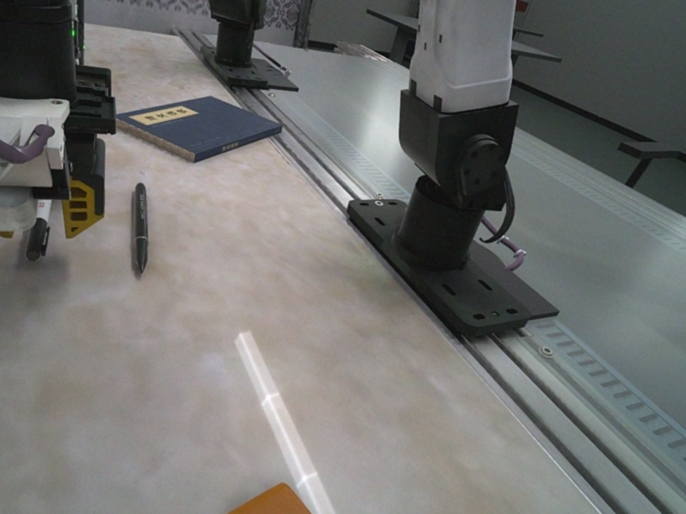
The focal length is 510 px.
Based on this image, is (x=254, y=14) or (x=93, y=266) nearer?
(x=93, y=266)

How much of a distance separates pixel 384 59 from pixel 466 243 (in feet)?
3.600

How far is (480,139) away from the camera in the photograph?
363 millimetres

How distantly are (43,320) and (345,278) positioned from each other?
224mm

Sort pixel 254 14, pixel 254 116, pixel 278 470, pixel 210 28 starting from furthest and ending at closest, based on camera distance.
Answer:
1. pixel 210 28
2. pixel 254 14
3. pixel 254 116
4. pixel 278 470

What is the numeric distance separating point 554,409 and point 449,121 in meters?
0.208

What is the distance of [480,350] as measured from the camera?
386 millimetres

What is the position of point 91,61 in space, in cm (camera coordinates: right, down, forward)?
(-38.5, -30.0, 75.0)

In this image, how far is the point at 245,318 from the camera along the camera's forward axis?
346 mm

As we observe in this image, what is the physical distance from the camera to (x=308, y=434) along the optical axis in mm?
279

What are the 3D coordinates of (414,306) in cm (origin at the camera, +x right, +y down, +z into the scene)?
(5.7, 4.0, 41.3)

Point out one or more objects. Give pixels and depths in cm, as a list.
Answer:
- black pen (139,238): 37.7 cm
- dark blue book (171,123): 58.5 cm

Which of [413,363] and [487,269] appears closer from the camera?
[413,363]

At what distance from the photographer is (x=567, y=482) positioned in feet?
0.991

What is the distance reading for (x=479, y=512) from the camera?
0.268 meters

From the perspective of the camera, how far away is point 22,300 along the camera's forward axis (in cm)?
30.5

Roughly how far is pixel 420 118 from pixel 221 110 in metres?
0.377

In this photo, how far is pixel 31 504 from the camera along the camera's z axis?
0.208m
